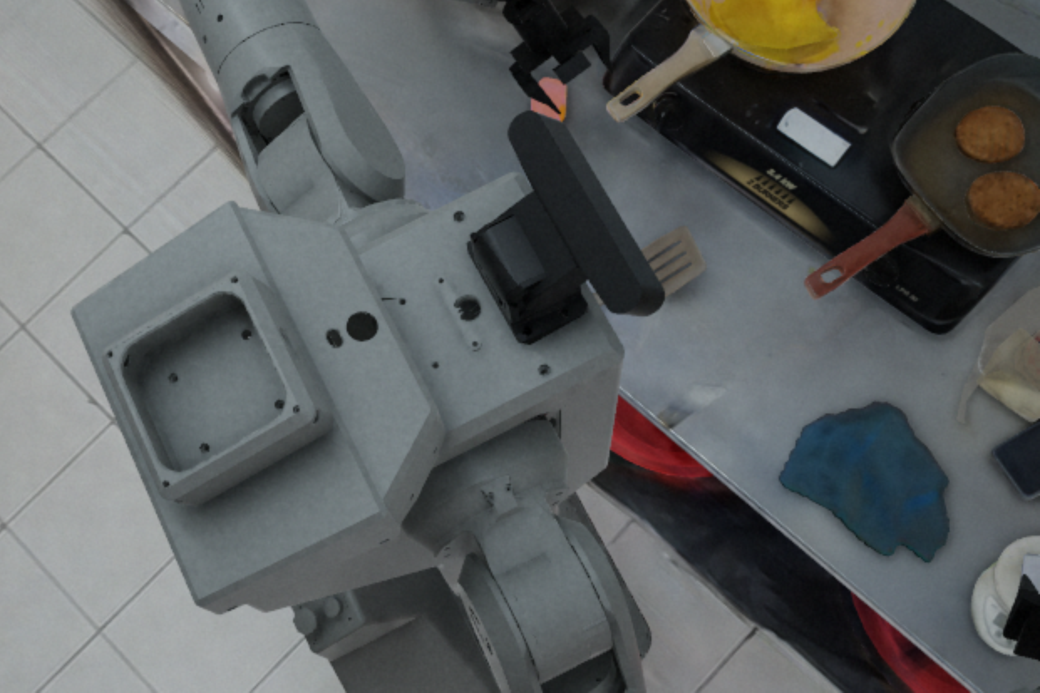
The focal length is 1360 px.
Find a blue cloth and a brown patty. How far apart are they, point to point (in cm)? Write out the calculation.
Blue cloth: pixel (898, 477), depth ≈ 170.6 cm
Brown patty: pixel (1000, 134), depth ≈ 172.0 cm
Offset in the image plane ≈ 45.4 cm
Depth offset = 172.0 - 170.6 = 1.4 cm
Total distance = √(offset in the image plane² + depth offset²) = √(45.4² + 1.4²) = 45.4 cm
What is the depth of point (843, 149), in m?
1.790
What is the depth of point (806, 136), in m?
1.802
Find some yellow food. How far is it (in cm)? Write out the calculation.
Position in the image: (751, 2)
Edge pixels: (712, 20), (815, 5)
Span in pixels = √((815 - 712)² + (20 - 5)²) = 104 px
True span ≈ 13.9 cm
Depth = focal length · true span / span in pixels = 1360 · 13.9 / 104 = 181.8 cm
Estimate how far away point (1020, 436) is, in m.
1.742
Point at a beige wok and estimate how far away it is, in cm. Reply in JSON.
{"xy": [841, 4], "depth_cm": 181.6}
